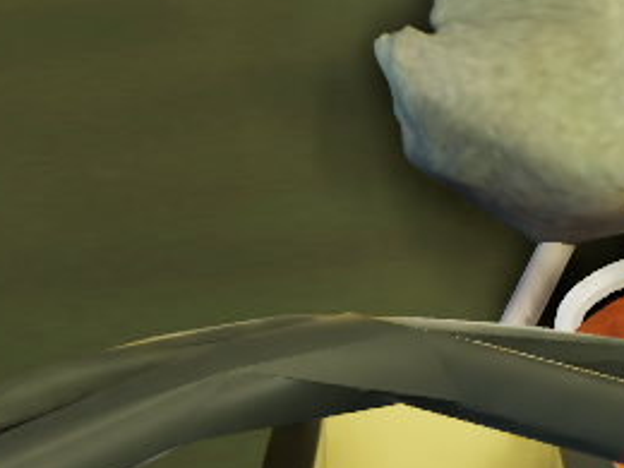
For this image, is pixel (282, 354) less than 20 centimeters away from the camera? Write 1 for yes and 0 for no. 1
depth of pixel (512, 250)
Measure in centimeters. The camera is 35.7 centimeters from pixel (512, 250).
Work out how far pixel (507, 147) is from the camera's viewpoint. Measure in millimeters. It's roughly 324 millimeters from the lens.
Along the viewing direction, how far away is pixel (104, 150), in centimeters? Its depth is about 37.4 centimeters.
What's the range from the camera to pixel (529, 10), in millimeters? I'd estimate 338 millimeters.
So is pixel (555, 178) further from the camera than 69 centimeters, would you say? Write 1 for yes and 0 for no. 0
